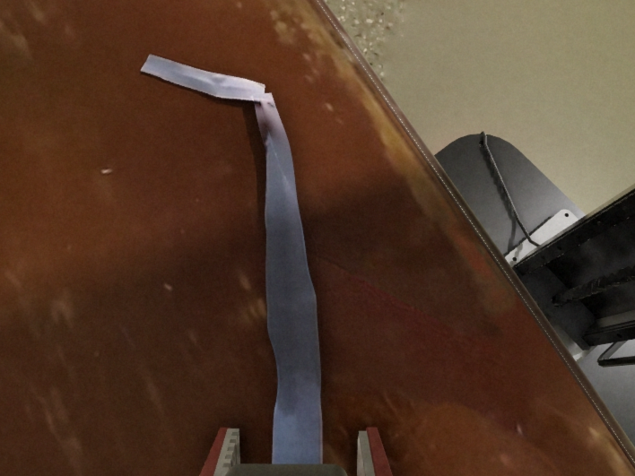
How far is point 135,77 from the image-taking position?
0.23m

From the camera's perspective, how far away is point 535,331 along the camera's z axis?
0.19 metres

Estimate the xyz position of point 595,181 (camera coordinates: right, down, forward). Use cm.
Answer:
(64.2, -13.1, 109.8)

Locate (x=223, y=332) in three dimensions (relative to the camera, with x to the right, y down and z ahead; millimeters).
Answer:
(-38, 38, 190)

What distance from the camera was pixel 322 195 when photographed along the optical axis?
0.685ft

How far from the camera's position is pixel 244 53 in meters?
0.23

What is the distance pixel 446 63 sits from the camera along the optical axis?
119.7 cm

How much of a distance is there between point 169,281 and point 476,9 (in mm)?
1316

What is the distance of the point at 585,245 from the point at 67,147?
1.812ft

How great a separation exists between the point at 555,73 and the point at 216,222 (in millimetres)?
1245

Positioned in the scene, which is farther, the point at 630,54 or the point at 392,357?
the point at 630,54

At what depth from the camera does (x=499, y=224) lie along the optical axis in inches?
28.65

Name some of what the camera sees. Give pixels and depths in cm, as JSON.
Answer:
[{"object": "long blue strip", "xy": [290, 333], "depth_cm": 18.5}]

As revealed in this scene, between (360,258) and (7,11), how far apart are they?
8.63 inches

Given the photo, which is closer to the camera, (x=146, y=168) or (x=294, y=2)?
(x=146, y=168)

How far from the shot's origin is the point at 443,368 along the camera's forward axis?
186 millimetres

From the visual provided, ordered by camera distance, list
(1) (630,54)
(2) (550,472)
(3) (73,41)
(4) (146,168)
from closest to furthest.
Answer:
(2) (550,472), (4) (146,168), (3) (73,41), (1) (630,54)

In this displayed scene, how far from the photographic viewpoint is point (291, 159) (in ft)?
0.69
